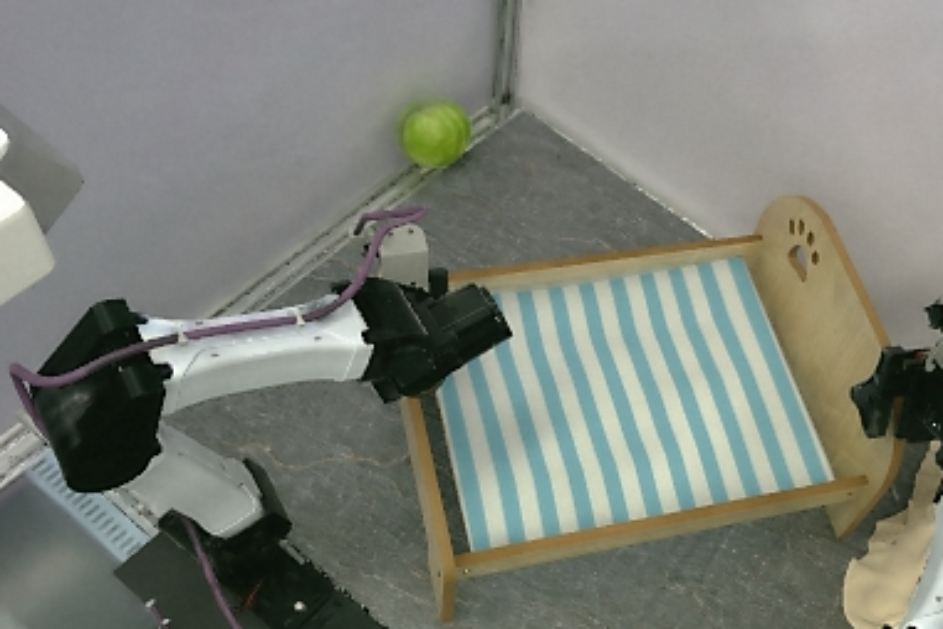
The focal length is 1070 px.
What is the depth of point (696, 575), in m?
1.238
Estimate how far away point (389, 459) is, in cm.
125.8
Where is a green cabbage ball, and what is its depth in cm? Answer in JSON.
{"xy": [429, 139], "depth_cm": 144.4}
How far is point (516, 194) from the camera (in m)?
1.500
